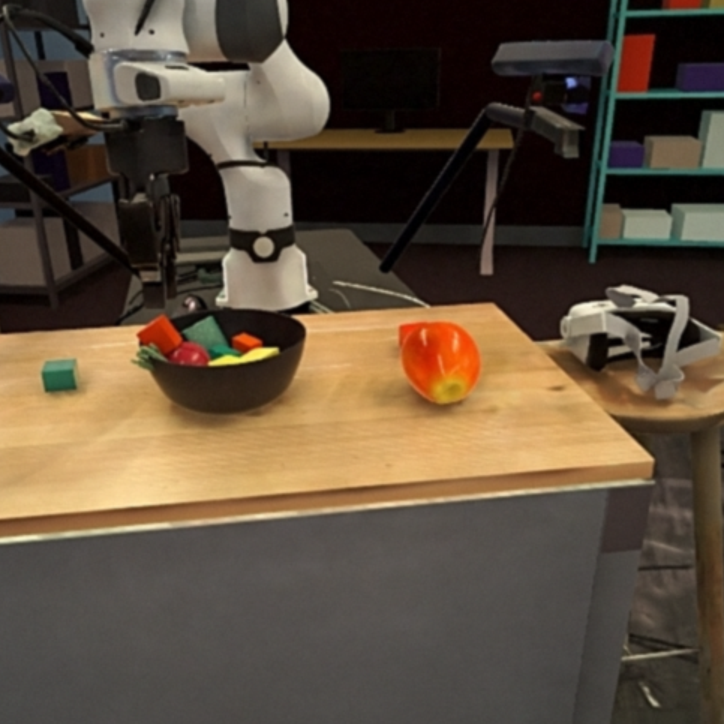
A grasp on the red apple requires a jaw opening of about 7.5 cm.
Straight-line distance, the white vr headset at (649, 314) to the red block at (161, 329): 73.5 cm.
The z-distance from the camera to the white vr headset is 111.8 cm.
